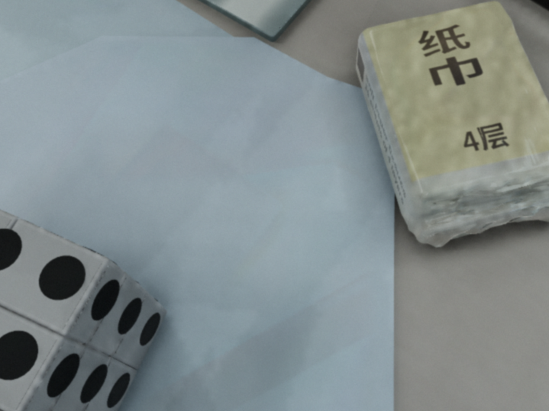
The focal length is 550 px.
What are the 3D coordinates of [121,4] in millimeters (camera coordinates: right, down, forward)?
(-68, -90, 256)

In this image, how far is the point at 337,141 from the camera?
218 mm

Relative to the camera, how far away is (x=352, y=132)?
21.9cm

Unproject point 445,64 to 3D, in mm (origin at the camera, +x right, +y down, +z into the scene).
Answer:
(62, -51, 197)

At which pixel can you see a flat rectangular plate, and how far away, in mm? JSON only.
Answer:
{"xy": [269, 13], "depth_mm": 242}

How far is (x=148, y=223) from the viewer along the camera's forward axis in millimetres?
212

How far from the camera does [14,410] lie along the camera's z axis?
13.1cm

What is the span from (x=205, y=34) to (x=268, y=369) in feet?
0.476

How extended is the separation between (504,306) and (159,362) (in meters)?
0.121

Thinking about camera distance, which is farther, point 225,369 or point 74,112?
point 74,112

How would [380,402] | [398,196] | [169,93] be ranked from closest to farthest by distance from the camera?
[380,402] → [398,196] → [169,93]

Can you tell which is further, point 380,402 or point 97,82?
point 97,82

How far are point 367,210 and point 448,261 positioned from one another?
3.5 centimetres

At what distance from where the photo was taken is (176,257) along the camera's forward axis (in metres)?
0.205

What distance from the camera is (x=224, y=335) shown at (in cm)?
19.2

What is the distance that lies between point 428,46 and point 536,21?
69 millimetres

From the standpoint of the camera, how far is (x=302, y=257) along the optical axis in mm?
201

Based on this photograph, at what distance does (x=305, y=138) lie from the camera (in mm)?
220
